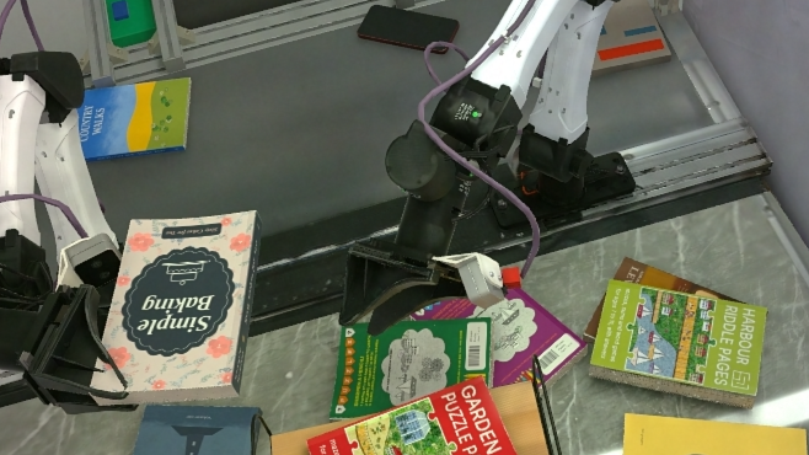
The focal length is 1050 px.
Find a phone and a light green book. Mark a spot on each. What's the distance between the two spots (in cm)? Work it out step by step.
Phone: at (392, 23), depth ≈ 169.6 cm
Light green book: at (644, 333), depth ≈ 130.2 cm
Difference across the image ≈ 57.2 cm
Depth difference = 169.6 - 130.2 = 39.4 cm
Distance = √(difference across the image² + depth difference²) = √(57.2² + 39.4²) = 69.5 cm
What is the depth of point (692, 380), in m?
1.25
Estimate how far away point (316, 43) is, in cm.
170.0
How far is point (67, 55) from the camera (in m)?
1.17
